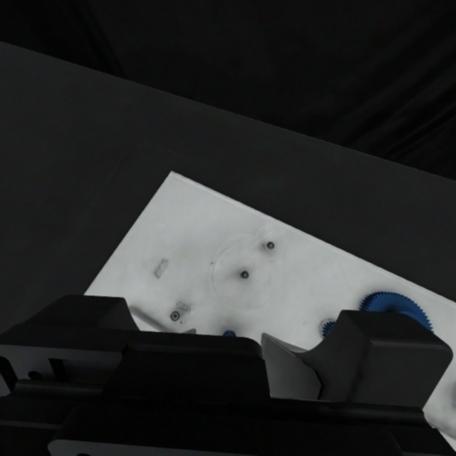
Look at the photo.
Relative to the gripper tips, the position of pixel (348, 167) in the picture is higher.
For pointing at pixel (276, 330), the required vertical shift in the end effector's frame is down.
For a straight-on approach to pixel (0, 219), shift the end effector 0.293 metres left and 0.077 metres up.
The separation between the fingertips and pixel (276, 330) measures 0.055 metres.
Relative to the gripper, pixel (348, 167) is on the right.
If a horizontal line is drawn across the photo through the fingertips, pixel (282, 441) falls below it.
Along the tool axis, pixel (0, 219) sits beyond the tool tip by 0.085 metres.
